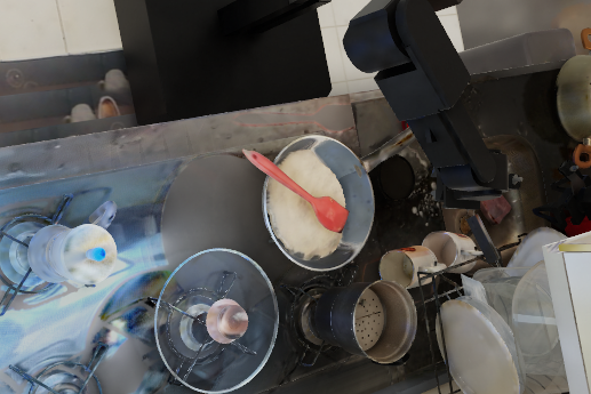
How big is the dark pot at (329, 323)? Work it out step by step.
True size ≈ 18.3 cm
Opposite edges: (315, 323), (417, 323)
Size in pixels = 417 - 315 = 102 px
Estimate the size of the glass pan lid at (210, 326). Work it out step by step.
True size ≈ 24.9 cm
Opposite edges: (168, 369), (265, 272)
Size in pixels = sqrt((265 - 168)^2 + (369 - 272)^2) = 137 px
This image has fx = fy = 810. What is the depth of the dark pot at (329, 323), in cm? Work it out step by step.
Distance = focal length * true size / size in pixels = 810 * 18.3 / 102 = 145.3 cm
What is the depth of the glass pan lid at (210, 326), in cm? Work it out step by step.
Distance = focal length * true size / size in pixels = 810 * 24.9 / 137 = 147.2 cm
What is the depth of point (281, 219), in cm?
147.3
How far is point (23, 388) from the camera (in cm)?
128.9
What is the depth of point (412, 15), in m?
1.12
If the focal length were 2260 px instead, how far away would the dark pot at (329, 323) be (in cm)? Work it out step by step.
Distance = focal length * true size / size in pixels = 2260 * 18.3 / 102 = 405.5 cm
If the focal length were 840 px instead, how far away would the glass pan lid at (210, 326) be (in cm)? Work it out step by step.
Distance = focal length * true size / size in pixels = 840 * 24.9 / 137 = 152.7 cm
